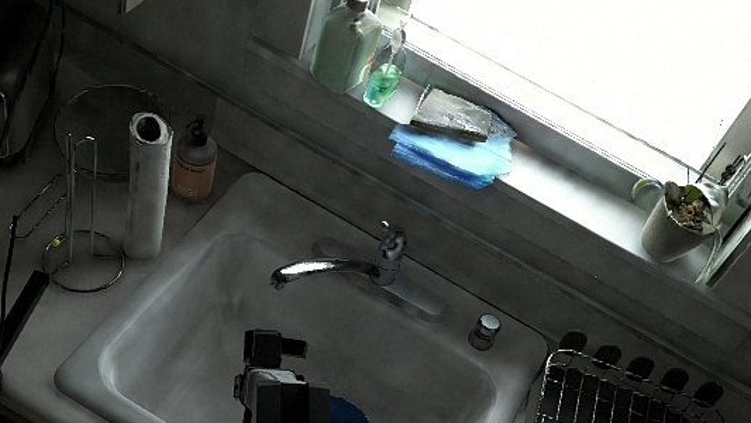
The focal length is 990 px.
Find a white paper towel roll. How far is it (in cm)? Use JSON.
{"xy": [145, 244], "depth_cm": 158.3}
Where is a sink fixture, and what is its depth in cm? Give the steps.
Pixel: (406, 293)
Opposite edges: (320, 238), (446, 308)
Span in pixels = sqrt((446 - 320)^2 + (308 - 238)^2) = 144 px
Real span: about 25.2 cm
Distance = focal length * real span / span in pixels = 990 * 25.2 / 144 = 173.2 cm
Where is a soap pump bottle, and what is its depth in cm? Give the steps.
Pixel: (360, 31)
Opposite edges: (317, 39), (373, 58)
Span in pixels = sqrt((373 - 317)^2 + (58 - 39)^2) = 59 px
Real span: about 9.5 cm
Distance = focal length * real span / span in pixels = 990 * 9.5 / 59 = 159.4 cm
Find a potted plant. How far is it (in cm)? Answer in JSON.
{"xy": [682, 210], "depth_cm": 151.7}
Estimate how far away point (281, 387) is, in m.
1.236
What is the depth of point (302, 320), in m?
1.776
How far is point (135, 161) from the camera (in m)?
1.438
